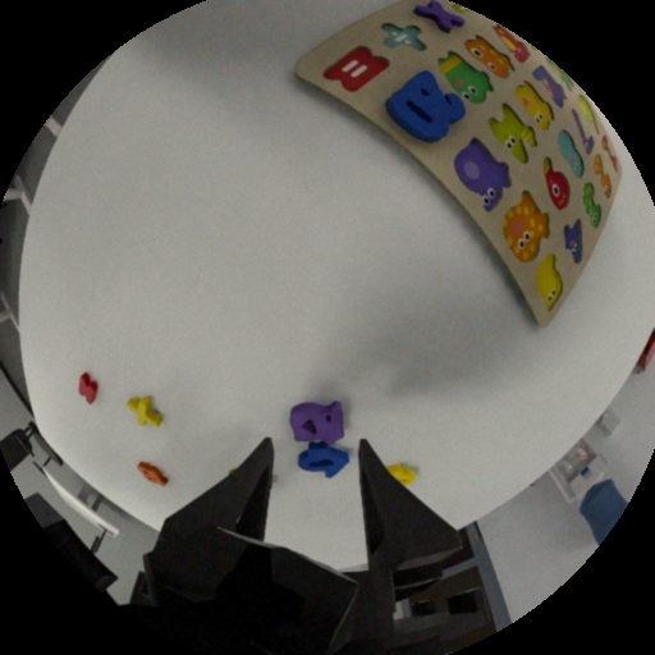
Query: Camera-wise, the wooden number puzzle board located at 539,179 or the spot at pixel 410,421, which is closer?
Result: The wooden number puzzle board located at 539,179
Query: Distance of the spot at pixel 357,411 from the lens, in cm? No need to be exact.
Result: Roughly 15 centimeters
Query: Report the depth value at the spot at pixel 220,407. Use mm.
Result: Roughly 148 millimeters
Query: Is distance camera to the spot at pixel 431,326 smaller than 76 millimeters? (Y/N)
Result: N
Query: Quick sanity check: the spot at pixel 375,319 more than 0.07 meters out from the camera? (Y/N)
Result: Y
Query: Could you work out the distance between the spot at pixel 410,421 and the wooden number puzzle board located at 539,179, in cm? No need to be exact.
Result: Roughly 19 centimeters
